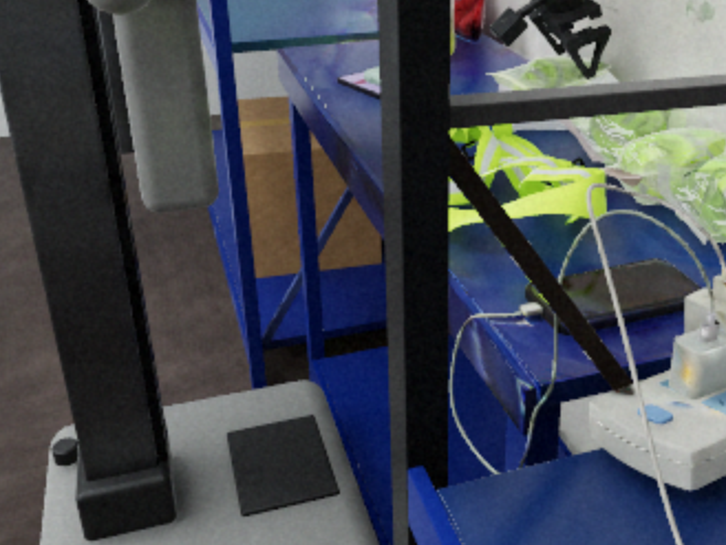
measured depth of the white power strip seen at (685, 429): 0.554 meters.
the spot at pixel (49, 385) camera depth: 2.019 meters.
the spot at pixel (131, 135) depth: 1.069 meters.
distant one of the spot at pixel (574, 254), the spot at pixel (168, 232): The spot at pixel (168, 232).
camera depth of the spot at pixel (596, 486): 0.569 meters.
camera-to-spot at pixel (215, 193) distance: 1.111 meters.
the spot at pixel (356, 407) distance from viewpoint: 1.726 meters.
